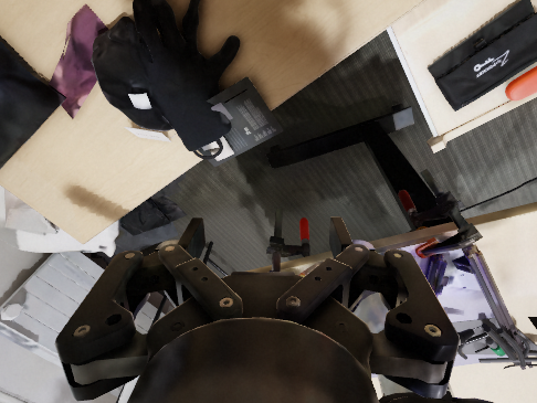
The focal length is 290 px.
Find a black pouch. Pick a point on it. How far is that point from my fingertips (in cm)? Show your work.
Where the fingertips would meet: at (267, 222), depth ≈ 21.3 cm
Black pouch: at (512, 43), depth ≈ 48.3 cm
Ahead = object depth − fingertip depth = 48.3 − 21.3 = 27.0 cm
Right of the fingertips ≈ 39.7 cm
Down from the fingertips ≈ -25.6 cm
Total distance = √(ahead² + right² + down²) = √(27.0² + 39.7² + (-25.6)²) = 54.4 cm
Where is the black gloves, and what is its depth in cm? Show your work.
Position in the image: (170, 94)
Edge pixels: (95, 69), (220, 76)
Apparent size = √((220 − 95)² + (76 − 69)²) = 125 px
Physical size ≈ 18.0 cm
Distance from the camera = focal length × physical size / apparent size = 290 × 18.0 / 125 = 41.8 cm
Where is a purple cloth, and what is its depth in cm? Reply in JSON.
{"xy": [79, 81], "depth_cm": 49.2}
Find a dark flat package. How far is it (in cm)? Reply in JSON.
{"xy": [245, 135], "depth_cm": 53.7}
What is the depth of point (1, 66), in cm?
46.5
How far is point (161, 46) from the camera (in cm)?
42.6
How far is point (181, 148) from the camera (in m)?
0.557
